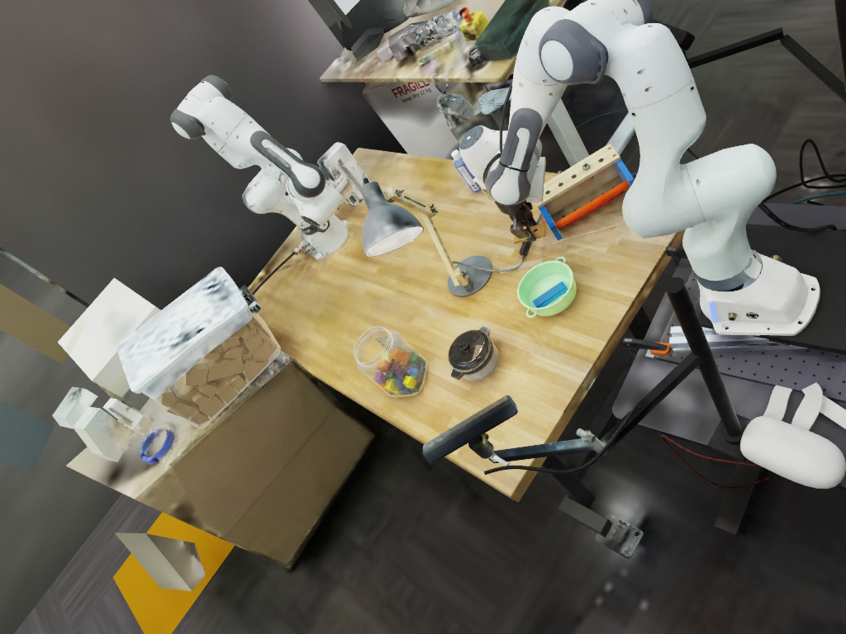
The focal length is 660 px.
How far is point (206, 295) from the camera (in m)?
2.093
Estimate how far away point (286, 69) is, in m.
3.138
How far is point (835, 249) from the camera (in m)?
1.335
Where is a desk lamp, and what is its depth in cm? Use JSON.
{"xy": [379, 230], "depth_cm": 153.6}
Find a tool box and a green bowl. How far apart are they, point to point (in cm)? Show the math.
Tool box: at (582, 198), depth: about 189.0 cm
Green bowl: at (542, 277), depth: about 179.8 cm
Offset in the image plane: about 26.6 cm
Depth offset = 189.0 - 179.8 = 9.2 cm
Straight-line distance = sqrt(offset in the image plane^2 + depth offset^2) = sqrt(26.6^2 + 9.2^2) = 28.1 cm
